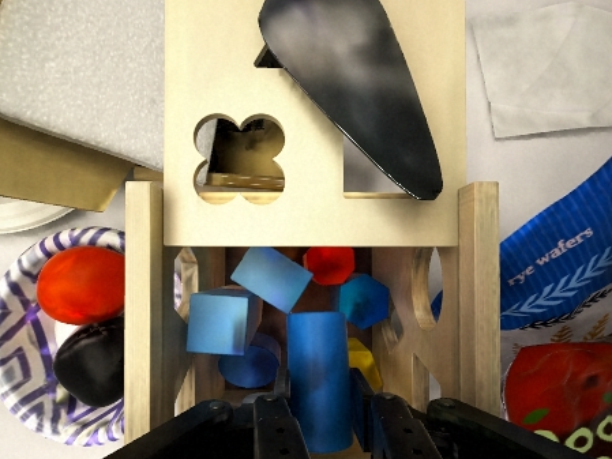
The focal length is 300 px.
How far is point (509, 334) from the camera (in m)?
0.19
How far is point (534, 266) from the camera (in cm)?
16.1
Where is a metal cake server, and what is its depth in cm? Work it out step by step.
Location: (340, 71)
Opposite edges: (316, 105), (395, 35)
Apparent size = sqrt((395 - 316)^2 + (105 - 35)^2) = 106 px
Real size ≈ 4.2 cm
Distance = focal length * real size / apparent size = 300 * 4.2 / 106 = 11.9 cm
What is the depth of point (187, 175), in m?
0.12
